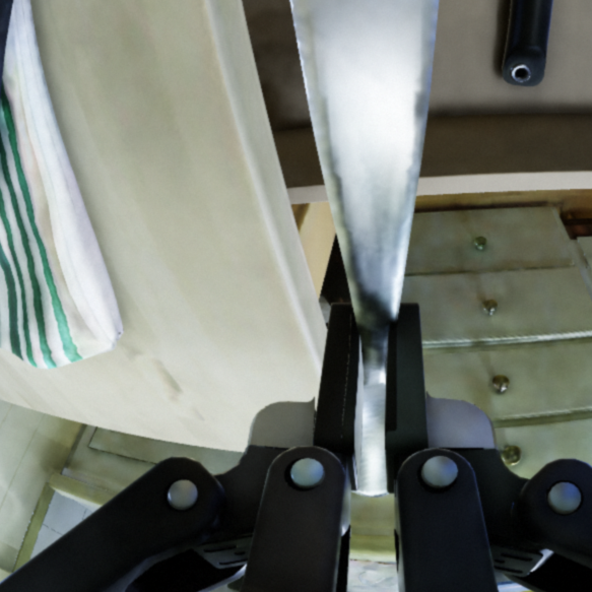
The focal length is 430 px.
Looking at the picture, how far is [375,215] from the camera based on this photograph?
6.5 cm

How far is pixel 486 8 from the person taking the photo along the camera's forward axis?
0.212 meters

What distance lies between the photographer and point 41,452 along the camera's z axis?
75.1cm

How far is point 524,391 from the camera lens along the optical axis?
67.1 cm

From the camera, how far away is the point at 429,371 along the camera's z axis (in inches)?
30.19

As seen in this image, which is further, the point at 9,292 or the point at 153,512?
the point at 9,292

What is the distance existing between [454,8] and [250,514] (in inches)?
11.39

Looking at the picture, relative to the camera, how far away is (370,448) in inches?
5.60

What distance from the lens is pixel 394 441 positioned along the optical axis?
66mm

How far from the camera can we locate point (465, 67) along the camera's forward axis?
9.62 inches

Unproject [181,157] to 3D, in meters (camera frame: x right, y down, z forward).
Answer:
(-0.040, -0.045, 0.136)

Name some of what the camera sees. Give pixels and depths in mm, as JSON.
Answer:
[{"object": "kitchen drawer", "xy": [484, 311], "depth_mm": 820}]

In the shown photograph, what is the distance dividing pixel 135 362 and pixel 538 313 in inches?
31.10

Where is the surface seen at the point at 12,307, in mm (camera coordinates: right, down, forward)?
(-143, 9, 185)

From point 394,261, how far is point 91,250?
145mm

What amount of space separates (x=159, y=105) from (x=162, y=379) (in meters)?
0.166

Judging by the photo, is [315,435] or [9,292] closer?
[315,435]

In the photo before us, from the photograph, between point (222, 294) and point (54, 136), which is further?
point (222, 294)
